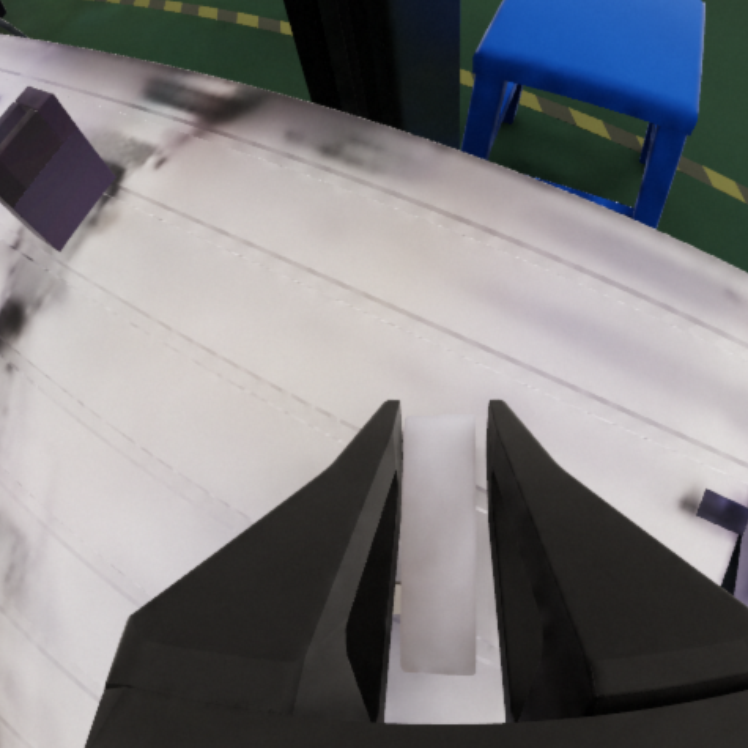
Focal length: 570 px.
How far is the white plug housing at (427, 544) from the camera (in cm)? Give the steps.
Actual span: about 1.4 cm
Endpoints: (401, 544), (475, 544)
Span in the image = 475 - 401 = 74 px
Distance = focal length * actual span / span in the image = 570 * 1.4 / 74 = 10.8 cm
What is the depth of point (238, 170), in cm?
18.4
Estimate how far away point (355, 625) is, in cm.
9.0
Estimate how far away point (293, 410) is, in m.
0.155
